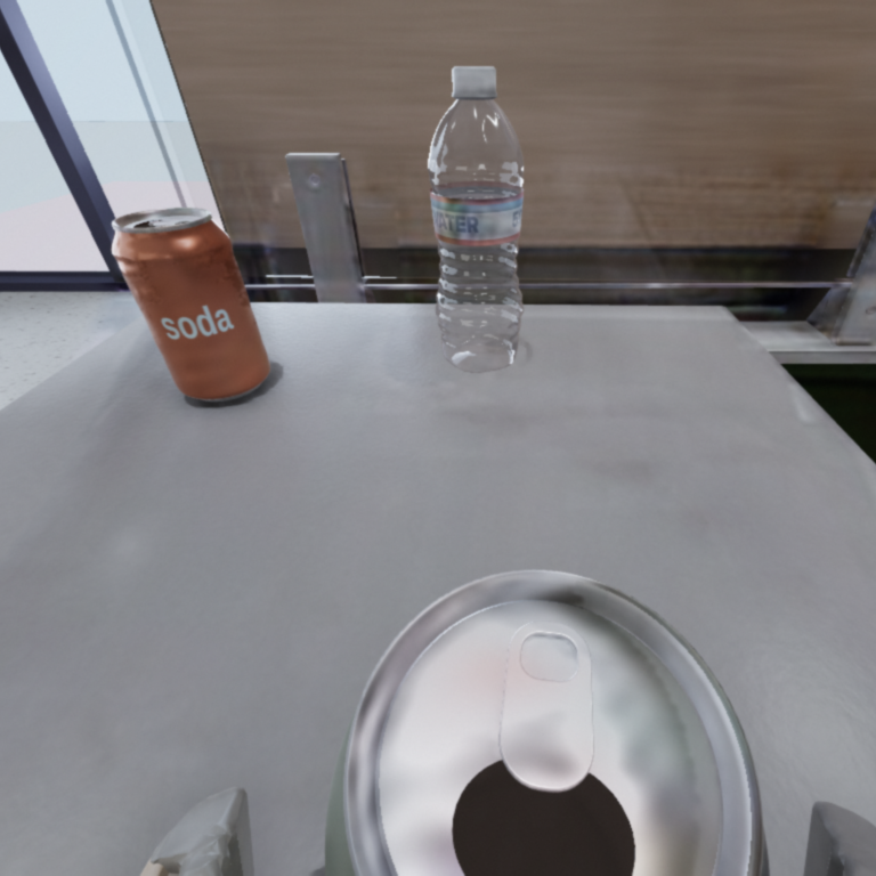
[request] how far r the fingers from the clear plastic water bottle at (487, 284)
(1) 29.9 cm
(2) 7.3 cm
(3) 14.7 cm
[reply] 1
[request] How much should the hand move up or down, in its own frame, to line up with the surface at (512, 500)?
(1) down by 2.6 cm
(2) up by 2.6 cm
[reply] 2
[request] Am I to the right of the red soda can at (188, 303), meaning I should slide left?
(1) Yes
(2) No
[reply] 1
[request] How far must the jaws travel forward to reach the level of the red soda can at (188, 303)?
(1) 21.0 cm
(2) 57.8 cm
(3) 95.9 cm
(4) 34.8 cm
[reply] 1
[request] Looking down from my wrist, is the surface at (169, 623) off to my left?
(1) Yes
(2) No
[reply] 1
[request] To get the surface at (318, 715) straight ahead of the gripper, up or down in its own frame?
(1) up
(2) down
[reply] 2
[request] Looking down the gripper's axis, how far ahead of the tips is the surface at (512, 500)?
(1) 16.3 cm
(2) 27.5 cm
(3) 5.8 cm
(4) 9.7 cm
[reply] 1
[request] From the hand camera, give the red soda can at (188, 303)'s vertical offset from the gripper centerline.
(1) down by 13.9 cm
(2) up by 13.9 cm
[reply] 2
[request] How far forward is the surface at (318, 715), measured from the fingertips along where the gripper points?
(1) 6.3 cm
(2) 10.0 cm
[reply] 1
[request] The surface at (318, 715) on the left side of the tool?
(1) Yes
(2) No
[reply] 1
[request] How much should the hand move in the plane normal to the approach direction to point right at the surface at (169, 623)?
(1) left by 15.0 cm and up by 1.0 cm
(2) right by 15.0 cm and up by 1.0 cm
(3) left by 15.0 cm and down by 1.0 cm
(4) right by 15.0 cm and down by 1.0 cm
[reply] 3
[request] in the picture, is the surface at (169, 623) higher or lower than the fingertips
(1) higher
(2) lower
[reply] 1
